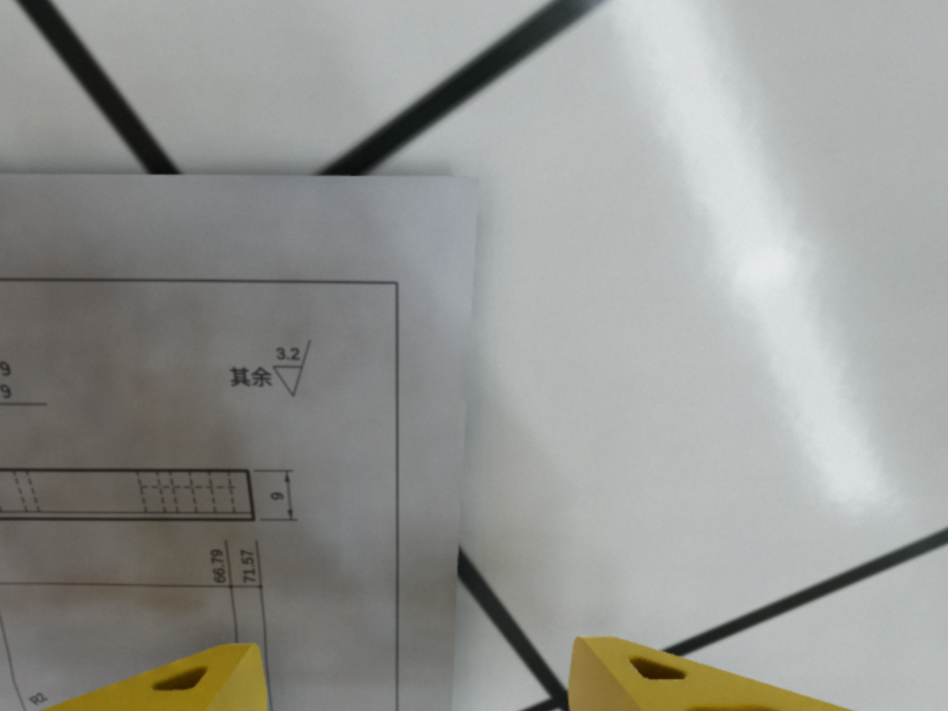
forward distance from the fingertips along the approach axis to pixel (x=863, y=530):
0.6 inches.
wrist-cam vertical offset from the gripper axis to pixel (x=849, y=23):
3.3 inches up.
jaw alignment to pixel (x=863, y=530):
2.9 inches right; 0.5 inches up.
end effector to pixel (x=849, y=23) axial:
0.6 inches.
